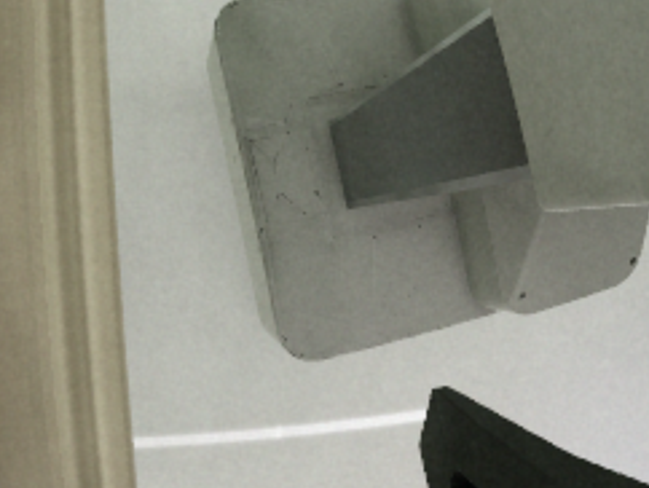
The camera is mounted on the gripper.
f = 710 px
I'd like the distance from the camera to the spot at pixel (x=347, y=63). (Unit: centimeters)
approximately 94.1 centimeters

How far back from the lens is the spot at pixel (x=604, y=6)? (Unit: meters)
approximately 0.313 meters

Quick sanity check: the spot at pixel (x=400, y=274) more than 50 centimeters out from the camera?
yep

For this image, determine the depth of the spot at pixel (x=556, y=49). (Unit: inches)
approximately 14.4 inches

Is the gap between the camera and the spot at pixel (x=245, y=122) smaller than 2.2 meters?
yep

